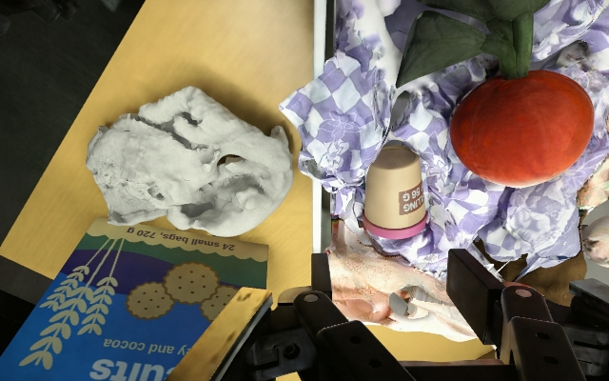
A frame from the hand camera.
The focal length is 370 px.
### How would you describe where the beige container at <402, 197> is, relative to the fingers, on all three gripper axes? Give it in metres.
Right 0.031 metres, then up 0.007 metres, then forward 0.101 metres.

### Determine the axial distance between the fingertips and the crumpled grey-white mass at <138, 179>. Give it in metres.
About 0.206 metres.

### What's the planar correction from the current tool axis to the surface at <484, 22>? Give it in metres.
Right 0.063 metres, then up 0.116 metres.

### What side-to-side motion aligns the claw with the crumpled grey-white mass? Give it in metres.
Left 0.205 metres.

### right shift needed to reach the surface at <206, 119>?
No.

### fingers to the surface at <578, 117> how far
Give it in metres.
About 0.142 metres.

